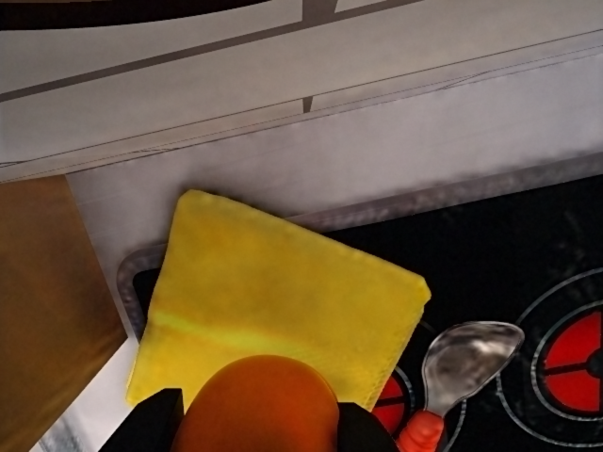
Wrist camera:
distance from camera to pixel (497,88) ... 5 inches
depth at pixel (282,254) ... 5 inches
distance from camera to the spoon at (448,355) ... 6 inches
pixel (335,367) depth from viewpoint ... 6 inches
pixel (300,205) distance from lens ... 5 inches
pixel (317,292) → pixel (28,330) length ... 4 inches
